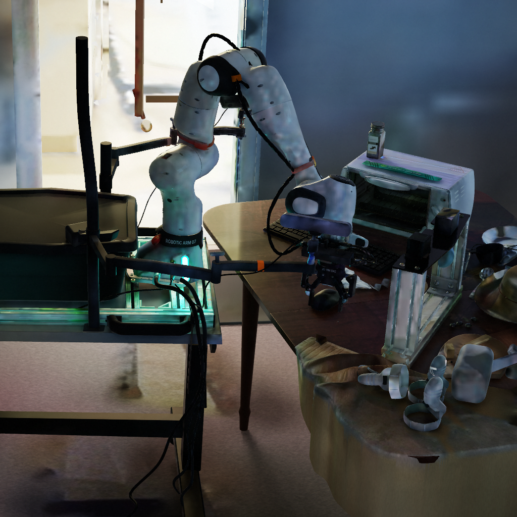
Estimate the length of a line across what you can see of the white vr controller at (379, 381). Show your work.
True size ≈ 12.4 cm
Opposite edges: (358, 381), (408, 381)
Size in the image = 408 - 358 = 50 px
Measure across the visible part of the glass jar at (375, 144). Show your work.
True size ≈ 9.7 cm
Opposite edges: (374, 158), (377, 129)
Size in the image = sqrt((377 - 374)^2 + (158 - 129)^2) = 29 px
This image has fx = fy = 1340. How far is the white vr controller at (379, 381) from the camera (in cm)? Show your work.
Depth = focal length * true size / size in the image = 1340 * 12.4 / 50 = 332.3 cm
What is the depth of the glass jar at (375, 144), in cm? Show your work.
Depth = focal length * true size / size in the image = 1340 * 9.7 / 29 = 448.2 cm
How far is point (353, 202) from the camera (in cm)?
344.7
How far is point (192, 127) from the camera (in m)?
3.591
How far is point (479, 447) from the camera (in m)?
3.118
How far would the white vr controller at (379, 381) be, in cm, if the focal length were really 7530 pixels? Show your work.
Depth = focal length * true size / size in the image = 7530 * 12.4 / 50 = 1867.4 cm
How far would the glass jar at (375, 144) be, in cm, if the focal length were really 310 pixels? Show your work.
Depth = focal length * true size / size in the image = 310 * 9.7 / 29 = 103.7 cm
